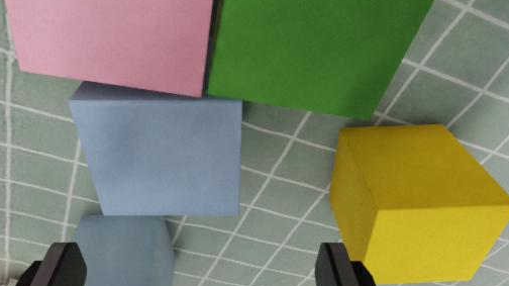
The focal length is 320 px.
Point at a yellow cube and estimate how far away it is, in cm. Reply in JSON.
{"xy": [401, 227], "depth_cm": 17.3}
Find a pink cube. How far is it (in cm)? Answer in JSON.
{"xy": [105, 6], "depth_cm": 10.9}
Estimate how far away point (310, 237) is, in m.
0.292
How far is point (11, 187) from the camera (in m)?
0.259
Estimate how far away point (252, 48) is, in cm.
11.8
